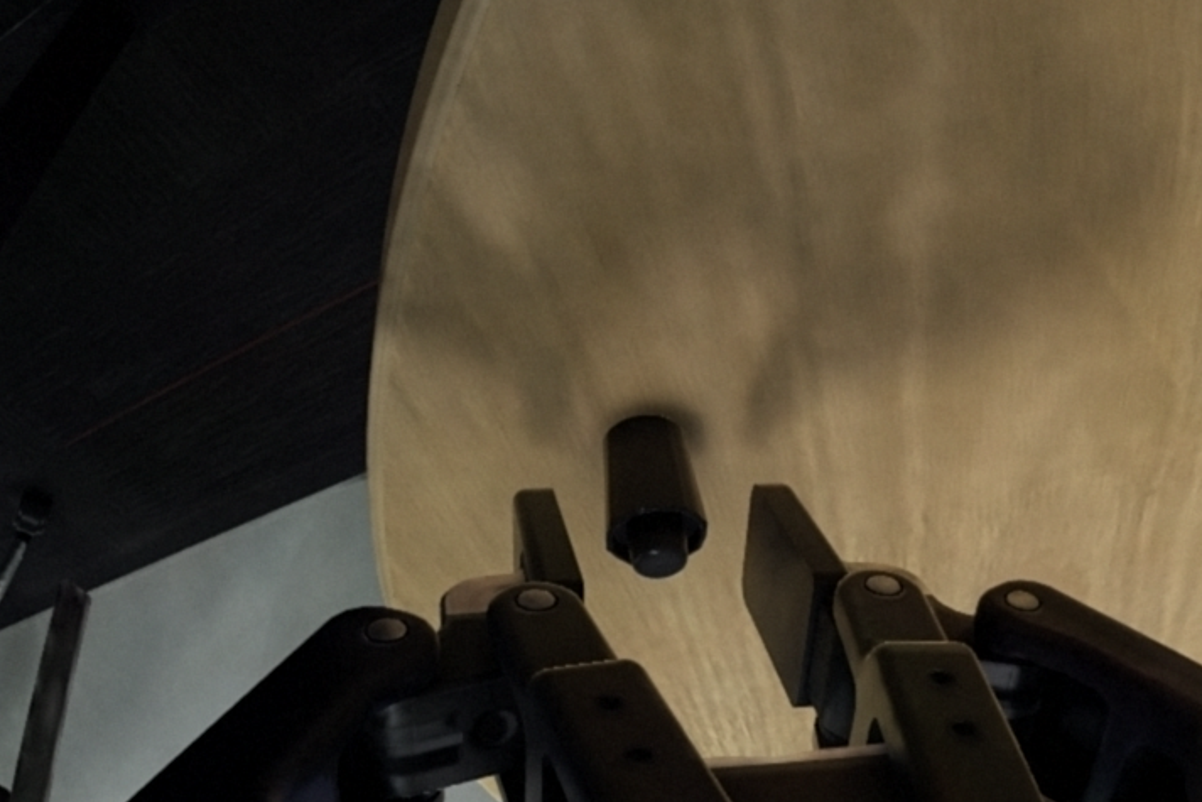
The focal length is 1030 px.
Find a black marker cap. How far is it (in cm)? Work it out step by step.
Location: (655, 485)
Edges: (652, 413), (657, 578)
Span in pixels = √((657 - 652)² + (578 - 413)²) = 165 px
Actual span ≈ 3.1 cm
Depth = focal length · actual span / span in pixels = 1030 · 3.1 / 165 = 19.4 cm
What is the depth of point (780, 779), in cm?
9.6
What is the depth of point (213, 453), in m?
1.225
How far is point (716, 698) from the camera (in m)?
0.279
